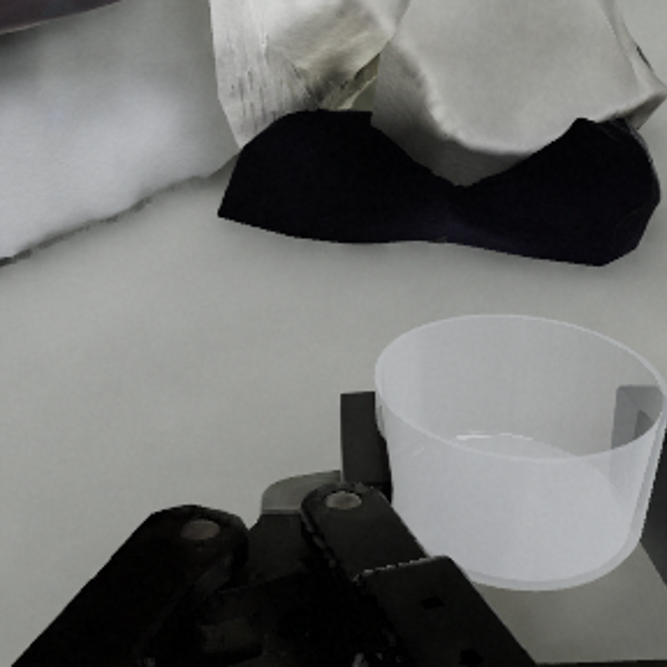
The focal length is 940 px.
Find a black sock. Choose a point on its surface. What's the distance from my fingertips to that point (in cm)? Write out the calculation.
Where the fingertips would meet: at (493, 435), depth ≈ 17.3 cm
Black sock: at (612, 204), depth ≈ 28.4 cm
Forward = object depth − fingertip depth = 28.4 − 17.3 = 11.1 cm
Right of the fingertips ≈ 5.3 cm
Down from the fingertips ≈ -5.8 cm
Distance = √(forward² + right² + down²) = √(11.1² + 5.3² + (-5.8)²) = 13.6 cm
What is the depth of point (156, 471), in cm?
25.6
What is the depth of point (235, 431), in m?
0.264
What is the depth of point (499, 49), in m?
0.298
